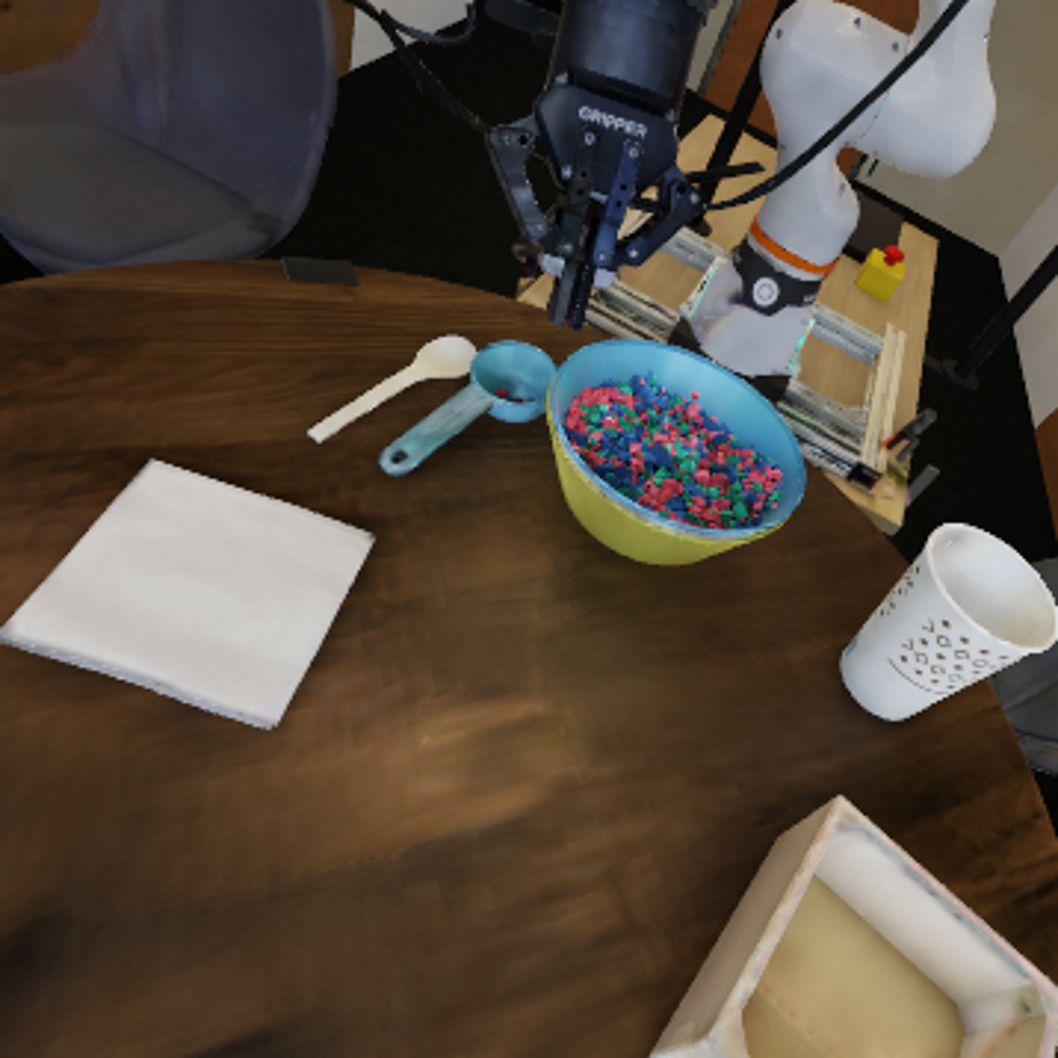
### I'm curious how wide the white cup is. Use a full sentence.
Side to side, the width of the white cup is about 75 millimeters.

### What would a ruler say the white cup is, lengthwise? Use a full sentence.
The object referred to as the white cup is roughly 130 millimeters long.

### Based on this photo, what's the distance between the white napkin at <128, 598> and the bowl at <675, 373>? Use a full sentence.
The 3D distance between the white napkin at <128, 598> and the bowl at <675, 373> comes to 361 millimeters.

